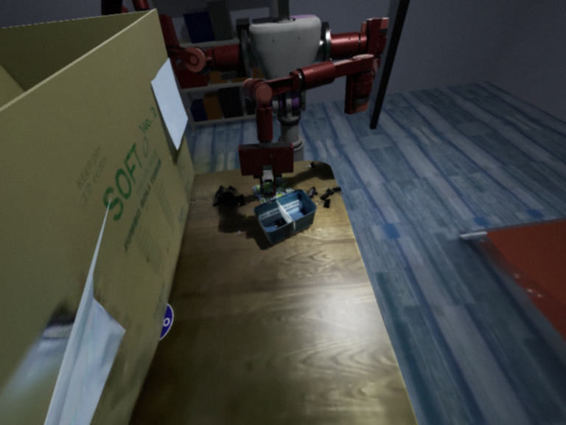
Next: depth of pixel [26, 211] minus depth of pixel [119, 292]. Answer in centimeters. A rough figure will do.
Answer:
-19 centimeters
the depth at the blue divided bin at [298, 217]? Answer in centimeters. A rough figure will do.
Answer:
90 centimeters
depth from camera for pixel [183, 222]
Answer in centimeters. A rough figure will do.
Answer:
91 centimeters
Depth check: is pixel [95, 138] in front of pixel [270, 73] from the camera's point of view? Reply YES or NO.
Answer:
YES
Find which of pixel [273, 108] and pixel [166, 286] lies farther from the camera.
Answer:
Pixel [273, 108]
